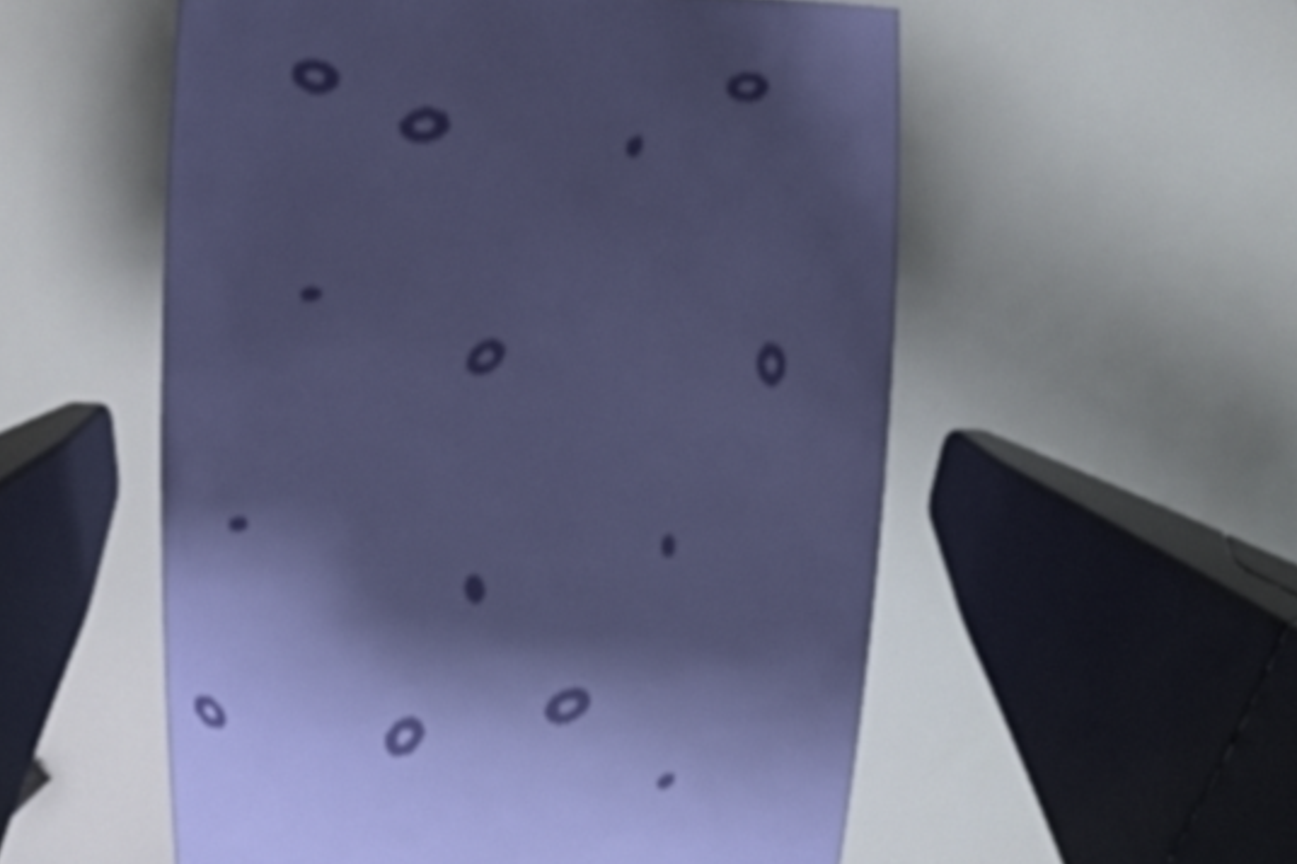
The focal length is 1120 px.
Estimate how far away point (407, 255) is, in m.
0.123
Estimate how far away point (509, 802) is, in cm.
12.7
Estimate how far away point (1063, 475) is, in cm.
9.5
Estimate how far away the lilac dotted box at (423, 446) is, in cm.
12.8
